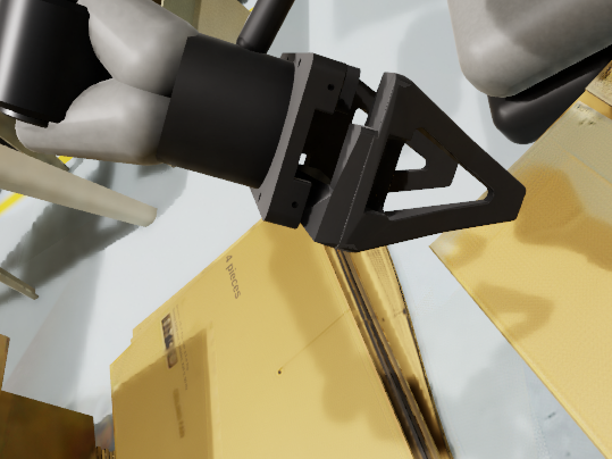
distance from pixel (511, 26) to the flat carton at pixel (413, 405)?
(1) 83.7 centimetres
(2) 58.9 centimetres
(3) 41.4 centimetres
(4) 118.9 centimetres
3

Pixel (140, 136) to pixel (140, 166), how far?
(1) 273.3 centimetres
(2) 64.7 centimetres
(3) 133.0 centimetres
3

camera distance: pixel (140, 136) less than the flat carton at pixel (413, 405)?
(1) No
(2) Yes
2

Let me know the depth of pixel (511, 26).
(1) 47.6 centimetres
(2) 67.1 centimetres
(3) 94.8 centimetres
2

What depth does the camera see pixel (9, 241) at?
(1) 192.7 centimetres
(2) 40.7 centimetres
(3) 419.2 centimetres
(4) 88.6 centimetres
1

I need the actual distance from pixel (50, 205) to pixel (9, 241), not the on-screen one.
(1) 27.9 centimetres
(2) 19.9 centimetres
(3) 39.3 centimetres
2

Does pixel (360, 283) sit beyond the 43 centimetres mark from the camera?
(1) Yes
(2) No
1

